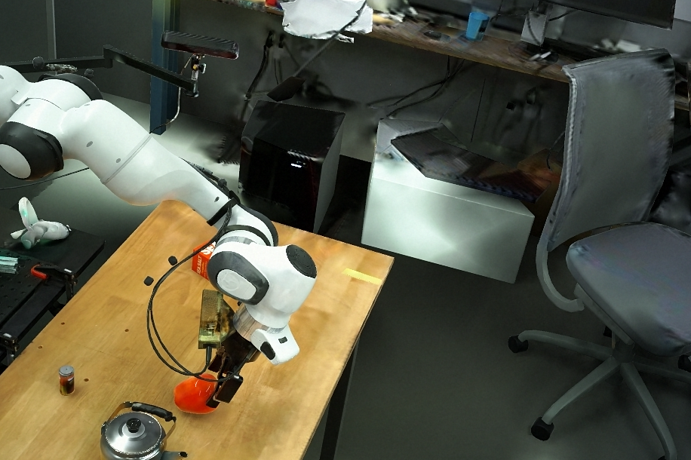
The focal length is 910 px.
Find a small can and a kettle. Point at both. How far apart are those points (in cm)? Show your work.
Small can: at (69, 381), depth ≈ 169.6 cm
Kettle: at (158, 452), depth ≈ 155.7 cm
Offset across the image ≈ 21.5 cm
Depth offset = 169.6 - 155.7 = 13.9 cm
Total distance = √(offset across the image² + depth offset²) = √(21.5² + 13.9²) = 25.6 cm
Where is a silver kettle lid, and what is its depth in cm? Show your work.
Location: (128, 425)
Opposite edges: (104, 433), (162, 433)
Size in the image = 162 - 104 = 58 px
Actual size ≈ 9.6 cm
Depth = focal length · actual size / size in the image = 910 · 9.6 / 58 = 150.6 cm
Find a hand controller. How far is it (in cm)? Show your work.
Location: (40, 226)
Opposite edges: (23, 245), (42, 219)
Size in the image = √((42 - 23)² + (245 - 219)²) = 32 px
Actual size ≈ 7.6 cm
Depth = focal length · actual size / size in the image = 910 · 7.6 / 32 = 216.1 cm
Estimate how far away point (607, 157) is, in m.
2.75
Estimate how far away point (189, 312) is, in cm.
195.5
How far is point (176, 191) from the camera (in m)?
1.54
